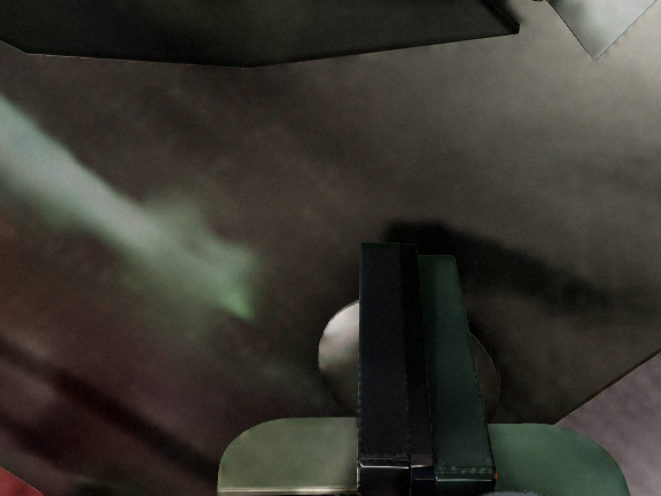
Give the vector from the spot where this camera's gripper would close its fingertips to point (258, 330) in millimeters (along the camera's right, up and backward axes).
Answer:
(-19, -4, -12)

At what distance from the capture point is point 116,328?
0.436 feet

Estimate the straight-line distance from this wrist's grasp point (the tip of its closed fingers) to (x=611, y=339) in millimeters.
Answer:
26

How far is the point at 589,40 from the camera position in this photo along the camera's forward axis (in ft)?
0.32

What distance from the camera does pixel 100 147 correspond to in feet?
0.39

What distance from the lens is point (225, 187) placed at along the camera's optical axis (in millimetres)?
117

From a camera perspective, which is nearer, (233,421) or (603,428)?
(233,421)

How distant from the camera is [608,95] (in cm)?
10.1

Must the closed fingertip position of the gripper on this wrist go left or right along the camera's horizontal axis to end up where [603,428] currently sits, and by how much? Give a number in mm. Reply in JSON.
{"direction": "right", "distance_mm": 339}

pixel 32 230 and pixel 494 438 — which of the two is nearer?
pixel 494 438

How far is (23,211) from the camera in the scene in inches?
4.94

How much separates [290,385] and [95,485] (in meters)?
0.04

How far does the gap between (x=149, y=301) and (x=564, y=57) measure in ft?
0.21

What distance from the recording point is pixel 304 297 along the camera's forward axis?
0.12 m

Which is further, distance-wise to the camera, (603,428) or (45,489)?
(603,428)

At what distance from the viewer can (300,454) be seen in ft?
0.28

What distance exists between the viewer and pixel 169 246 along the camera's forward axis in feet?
0.41

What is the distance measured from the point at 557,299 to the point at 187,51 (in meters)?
0.05

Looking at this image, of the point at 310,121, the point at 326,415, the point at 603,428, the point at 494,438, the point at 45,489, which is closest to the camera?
the point at 494,438

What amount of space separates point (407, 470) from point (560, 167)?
1.72 inches

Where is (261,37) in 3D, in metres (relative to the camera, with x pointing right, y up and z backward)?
(-0.007, 0.023, -0.101)

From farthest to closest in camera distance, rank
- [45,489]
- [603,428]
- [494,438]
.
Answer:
[603,428] → [45,489] → [494,438]

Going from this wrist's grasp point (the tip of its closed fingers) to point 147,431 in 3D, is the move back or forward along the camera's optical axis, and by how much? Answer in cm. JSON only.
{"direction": "forward", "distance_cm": 2.6}

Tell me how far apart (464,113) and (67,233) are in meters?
0.06

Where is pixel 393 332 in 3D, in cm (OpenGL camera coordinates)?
(0.6, -0.8, -9.4)

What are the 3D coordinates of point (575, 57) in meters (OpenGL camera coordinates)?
(0.026, 0.020, -0.100)

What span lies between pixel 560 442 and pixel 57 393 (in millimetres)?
83
